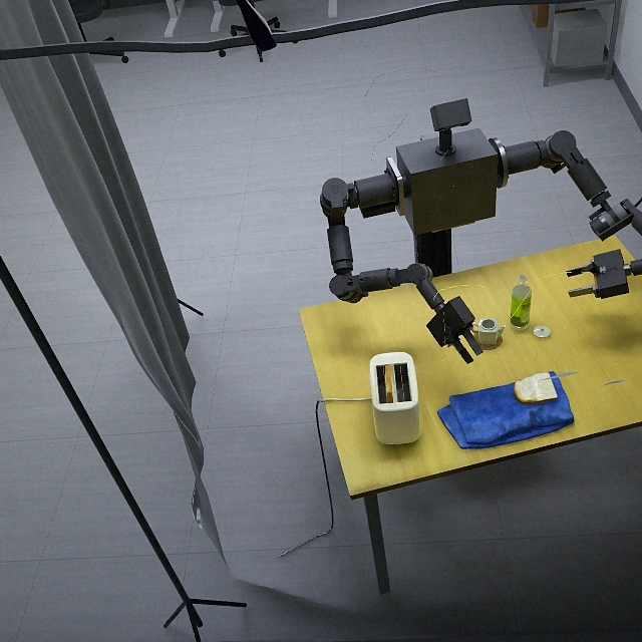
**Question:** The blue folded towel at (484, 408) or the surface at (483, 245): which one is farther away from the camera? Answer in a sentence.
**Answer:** Of the blue folded towel at (484, 408) and the surface at (483, 245), the more remote from the camera is the surface at (483, 245).

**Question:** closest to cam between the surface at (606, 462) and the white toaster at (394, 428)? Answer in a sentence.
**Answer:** Looking at the surface at (606, 462) and the white toaster at (394, 428), what sits nearer the lens is the white toaster at (394, 428).

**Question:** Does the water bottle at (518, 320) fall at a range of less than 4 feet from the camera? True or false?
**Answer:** False

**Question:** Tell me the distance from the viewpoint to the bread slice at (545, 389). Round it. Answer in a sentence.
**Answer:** The distance between the lens and the bread slice at (545, 389) is 7 feet.

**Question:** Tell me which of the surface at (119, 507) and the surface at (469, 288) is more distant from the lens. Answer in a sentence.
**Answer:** As for the surface at (119, 507) and the surface at (469, 288), the farther away is the surface at (119, 507).

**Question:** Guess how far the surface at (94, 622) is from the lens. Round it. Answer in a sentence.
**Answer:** The surface at (94, 622) has a depth from the camera of 9 feet.

